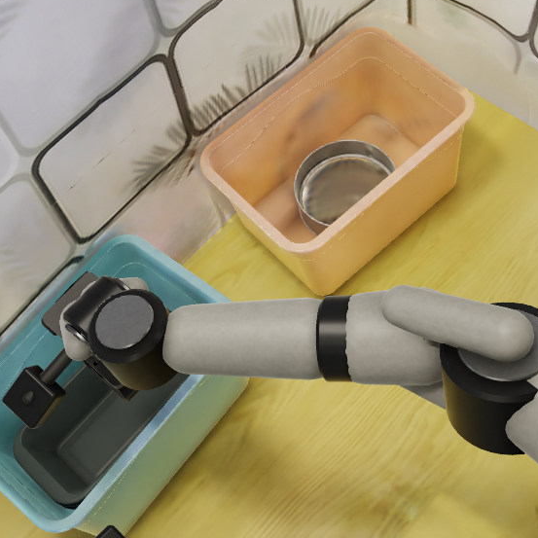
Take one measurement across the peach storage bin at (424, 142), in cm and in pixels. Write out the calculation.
True span ≈ 32.6 cm
Opposite edges: (253, 233), (440, 70)
Span in pixels = √((440 - 253)² + (233 - 70)²) = 248 px
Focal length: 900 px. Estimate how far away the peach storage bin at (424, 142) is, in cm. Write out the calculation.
Distance from the camera = focal length · true span / span in pixels = 900 · 32.6 / 248 = 118.3 cm
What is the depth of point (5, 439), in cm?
112.5
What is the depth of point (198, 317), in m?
0.678
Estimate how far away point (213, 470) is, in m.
1.126
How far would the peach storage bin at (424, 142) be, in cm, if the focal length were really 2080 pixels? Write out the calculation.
Distance from the camera = focal length · true span / span in pixels = 2080 · 32.6 / 248 = 273.4 cm
